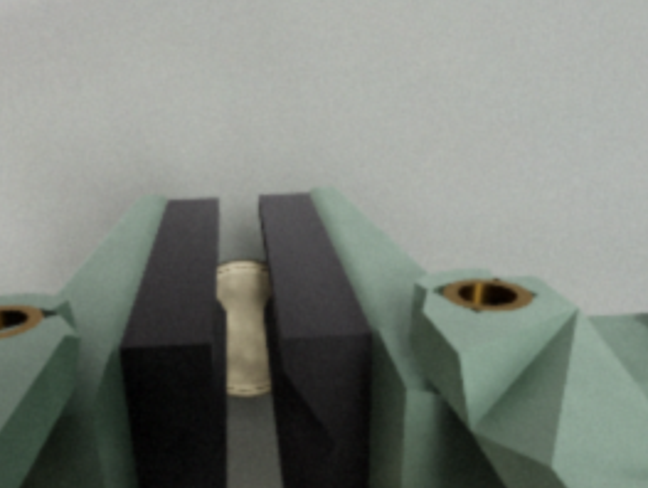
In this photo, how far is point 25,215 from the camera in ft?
0.423

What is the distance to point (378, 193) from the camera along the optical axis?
0.447 ft

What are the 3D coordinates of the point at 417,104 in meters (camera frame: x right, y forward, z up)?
(0.017, 0.139, 0.026)

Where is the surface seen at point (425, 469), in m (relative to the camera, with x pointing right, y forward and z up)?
(0.007, 0.046, -0.016)

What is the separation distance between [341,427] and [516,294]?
0.020m

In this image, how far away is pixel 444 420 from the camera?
4.5cm

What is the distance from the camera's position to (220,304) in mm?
105

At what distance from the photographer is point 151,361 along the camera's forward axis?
2.13 inches

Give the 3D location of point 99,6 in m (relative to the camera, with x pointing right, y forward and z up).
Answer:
(-0.044, 0.135, 0.046)

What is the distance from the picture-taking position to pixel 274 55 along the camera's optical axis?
5.40 inches

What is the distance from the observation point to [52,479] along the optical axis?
0.140 ft

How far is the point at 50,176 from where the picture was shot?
0.427 ft

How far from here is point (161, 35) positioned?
0.444 ft

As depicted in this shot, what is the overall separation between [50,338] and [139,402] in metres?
0.015
